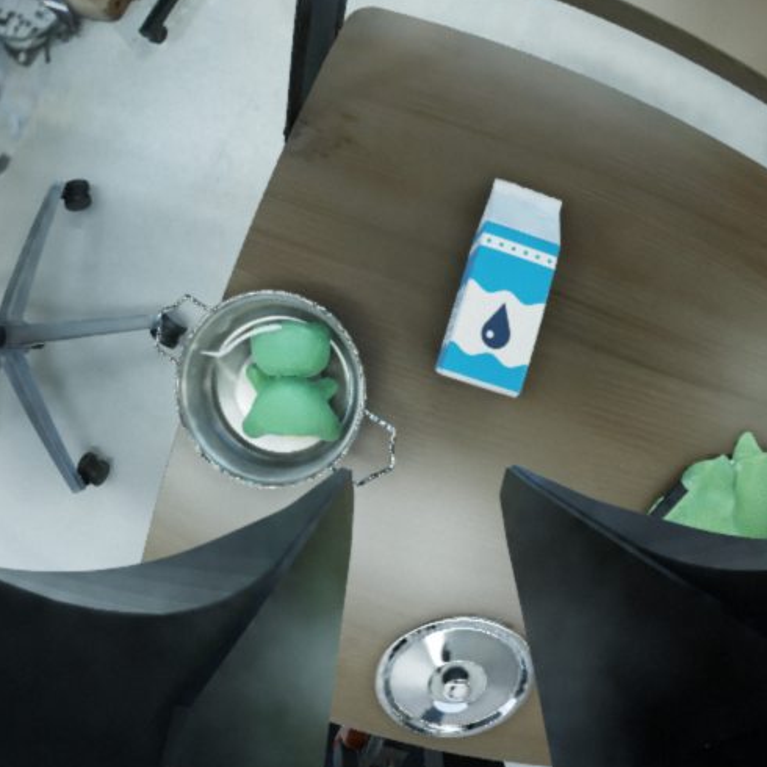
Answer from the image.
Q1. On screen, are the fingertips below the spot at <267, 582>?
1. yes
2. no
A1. 2

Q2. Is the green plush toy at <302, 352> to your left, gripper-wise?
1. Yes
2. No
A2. 1

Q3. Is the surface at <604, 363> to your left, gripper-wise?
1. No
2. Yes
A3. 1

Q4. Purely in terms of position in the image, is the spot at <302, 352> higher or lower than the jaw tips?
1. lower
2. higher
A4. 2

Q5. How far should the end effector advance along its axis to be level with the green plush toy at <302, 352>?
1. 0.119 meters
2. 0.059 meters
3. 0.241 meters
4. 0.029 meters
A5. 1

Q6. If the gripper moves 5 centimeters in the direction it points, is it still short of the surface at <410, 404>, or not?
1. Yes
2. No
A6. 1

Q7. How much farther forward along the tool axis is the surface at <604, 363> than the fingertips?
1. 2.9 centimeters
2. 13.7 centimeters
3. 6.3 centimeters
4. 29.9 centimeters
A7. 2

